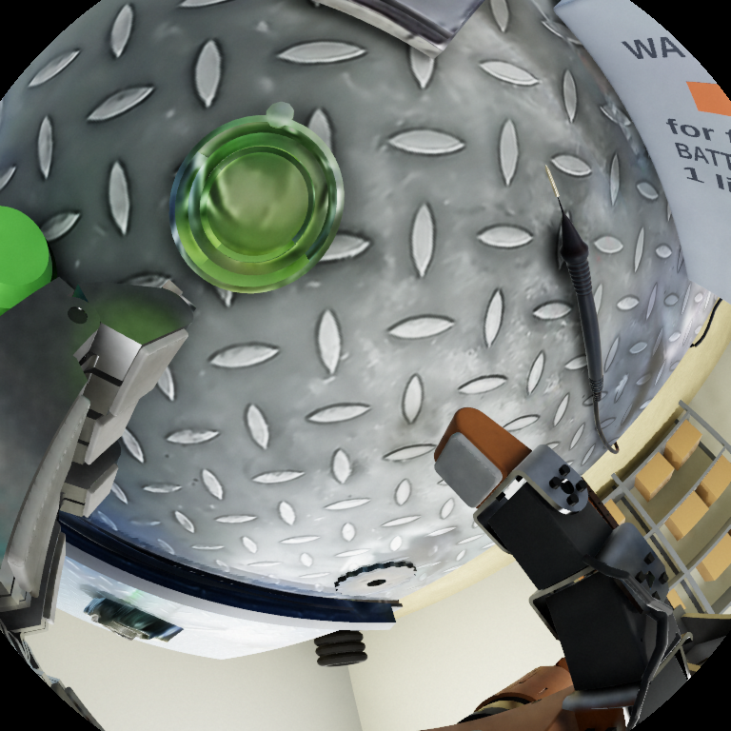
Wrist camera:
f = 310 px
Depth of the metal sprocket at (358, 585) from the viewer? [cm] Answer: 22.7 cm
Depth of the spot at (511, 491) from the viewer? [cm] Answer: 19.9 cm
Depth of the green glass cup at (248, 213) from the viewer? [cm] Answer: 8.0 cm
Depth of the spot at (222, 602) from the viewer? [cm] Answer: 17.6 cm
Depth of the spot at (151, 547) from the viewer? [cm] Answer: 16.3 cm
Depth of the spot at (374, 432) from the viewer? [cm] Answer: 13.8 cm
